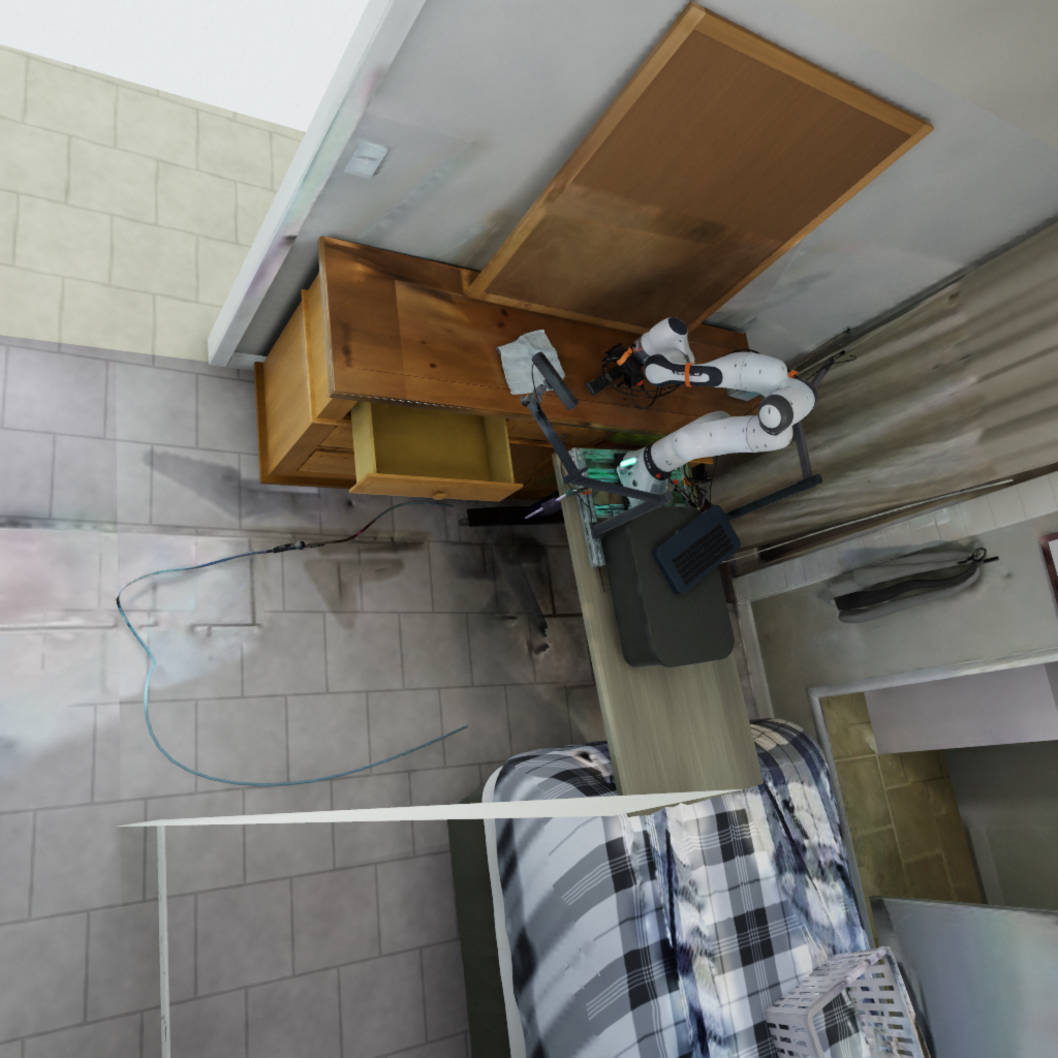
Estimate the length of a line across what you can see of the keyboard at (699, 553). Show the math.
Real size ~ 17.5 cm
Edges: (681, 528), (712, 570)
Size in pixels = sqrt((712 - 681)**2 + (570 - 528)**2) = 52 px
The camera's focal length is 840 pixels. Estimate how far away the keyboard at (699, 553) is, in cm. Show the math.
Depth = focal length * real size / size in pixels = 840 * 17.5 / 52 = 282.7 cm
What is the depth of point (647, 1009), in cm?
241.1
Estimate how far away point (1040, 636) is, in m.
2.98
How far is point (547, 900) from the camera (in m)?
2.48
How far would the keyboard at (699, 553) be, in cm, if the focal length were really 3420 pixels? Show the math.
Depth = focal length * real size / size in pixels = 3420 * 17.5 / 52 = 1151.0 cm
